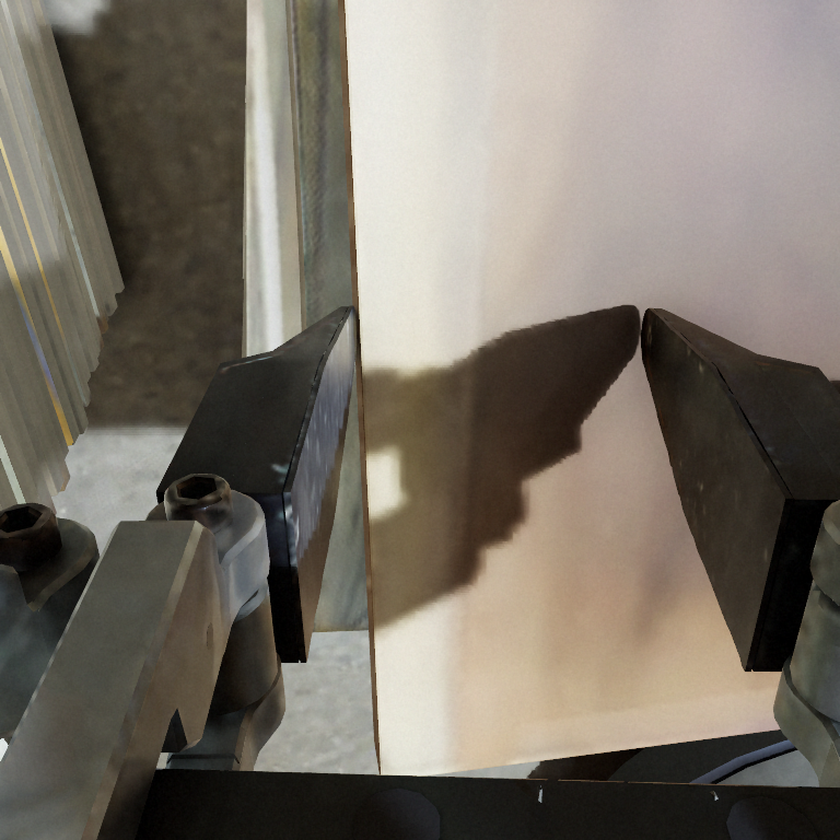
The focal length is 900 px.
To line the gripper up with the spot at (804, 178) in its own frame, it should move 45 millimetres right and 20 millimetres up.
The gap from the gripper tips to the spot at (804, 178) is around 50 millimetres.
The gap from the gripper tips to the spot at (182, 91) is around 354 millimetres.
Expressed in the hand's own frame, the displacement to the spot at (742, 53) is 33 millimetres right, 37 millimetres up and 10 millimetres forward.
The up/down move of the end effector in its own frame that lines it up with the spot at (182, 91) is 22 millimetres down.
